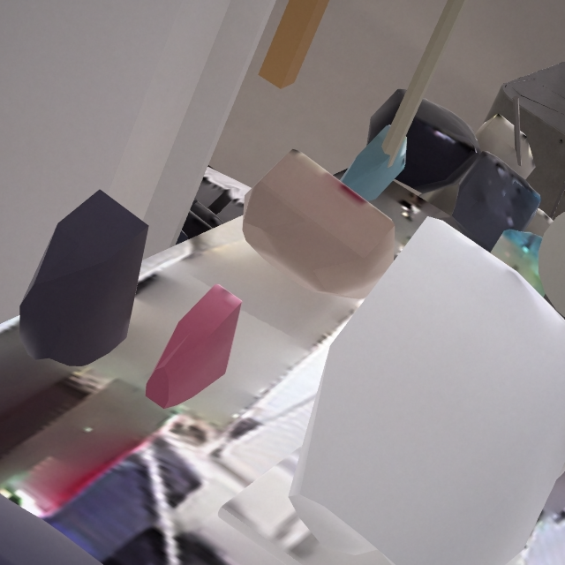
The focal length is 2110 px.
what is distance of the spot at (517, 173) to the camera
Use meters.
2.24
Which is closer to the camera if you compare the spot at (499, 129) and the spot at (233, 199)?
spot at (499, 129)
Distance of the spot at (435, 192) from the lens, in meters?
2.27
How far from the spot at (523, 175) is the spot at (499, 129), in meters?
0.06
Tell me the distance from the viewpoint to the spot at (514, 161). Use meters.
2.23
